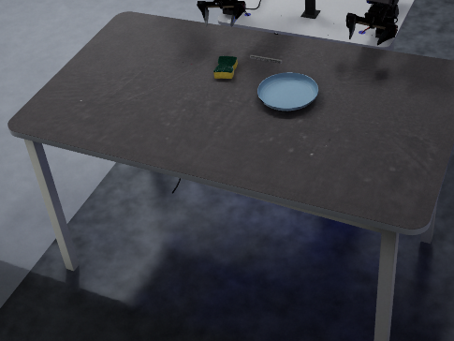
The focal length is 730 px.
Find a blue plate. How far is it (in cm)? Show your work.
Pixel: (275, 96)
Endpoints: (257, 91), (318, 91)
Apparent size = 318 − 257 = 61 px
Actual size ≈ 19.6 cm
Distance from the camera = focal length × actual size ÷ apparent size = 730 × 19.6 ÷ 61 = 234.6 cm
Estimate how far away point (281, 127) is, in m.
2.27
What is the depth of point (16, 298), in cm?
283.2
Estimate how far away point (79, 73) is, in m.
2.64
